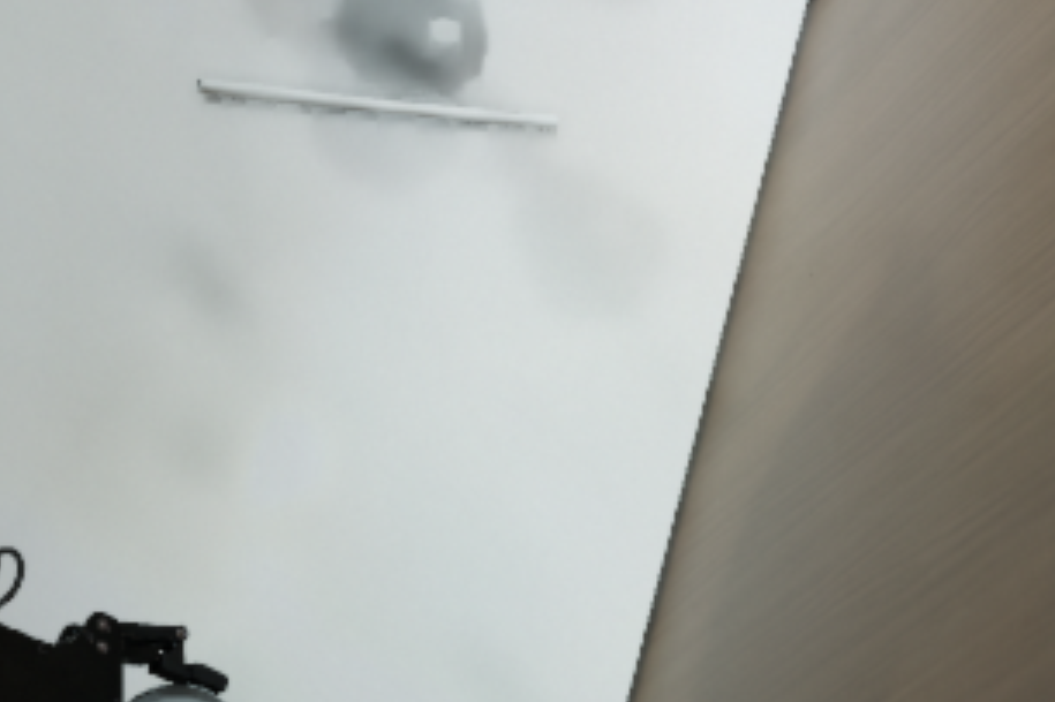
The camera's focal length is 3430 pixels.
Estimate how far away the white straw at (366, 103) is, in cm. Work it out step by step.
Physical size ≈ 21.4 cm
Opposite edges: (197, 86), (556, 123)
Size in pixels = √((556 − 197)² + (123 − 86)²) = 361 px
Depth = focal length × physical size ÷ size in pixels = 3430 × 21.4 ÷ 361 = 203.3 cm
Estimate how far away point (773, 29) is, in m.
2.089
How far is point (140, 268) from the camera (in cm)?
185.7
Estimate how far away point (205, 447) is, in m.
1.824
